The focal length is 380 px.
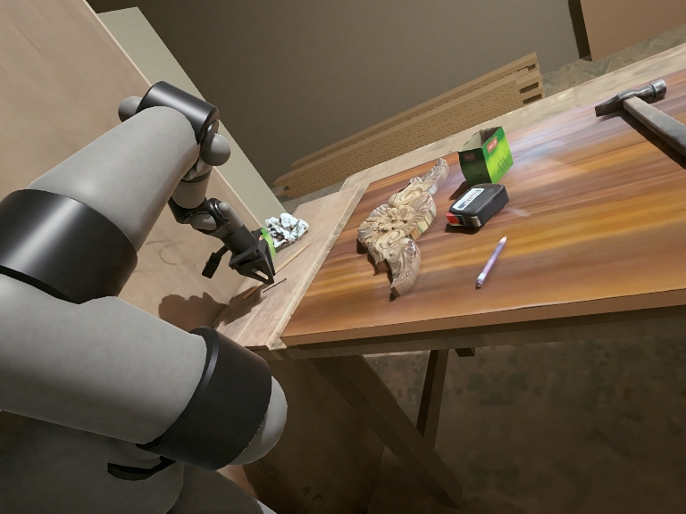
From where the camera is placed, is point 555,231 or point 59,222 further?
point 555,231

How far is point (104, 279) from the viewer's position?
0.791ft

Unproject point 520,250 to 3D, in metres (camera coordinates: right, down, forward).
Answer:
(0.232, -0.009, 0.499)

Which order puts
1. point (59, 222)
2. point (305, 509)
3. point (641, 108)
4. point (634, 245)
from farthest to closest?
point (305, 509) → point (641, 108) → point (634, 245) → point (59, 222)

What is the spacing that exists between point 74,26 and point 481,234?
87.0 cm

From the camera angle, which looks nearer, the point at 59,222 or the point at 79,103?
the point at 59,222

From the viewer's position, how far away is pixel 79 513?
26.8 cm

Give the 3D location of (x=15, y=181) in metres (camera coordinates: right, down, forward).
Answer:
(-0.545, -0.126, 0.636)

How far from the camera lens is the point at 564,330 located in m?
0.444

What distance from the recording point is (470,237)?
0.579m

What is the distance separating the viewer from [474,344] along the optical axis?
20.14 inches

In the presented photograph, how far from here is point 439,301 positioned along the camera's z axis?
50.0 centimetres

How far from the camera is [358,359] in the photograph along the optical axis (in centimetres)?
82.0

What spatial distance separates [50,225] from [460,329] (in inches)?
17.01

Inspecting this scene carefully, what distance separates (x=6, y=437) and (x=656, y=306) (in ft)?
1.783

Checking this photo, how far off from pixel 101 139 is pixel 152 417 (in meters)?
0.214

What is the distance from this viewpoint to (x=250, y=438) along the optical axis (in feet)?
0.933
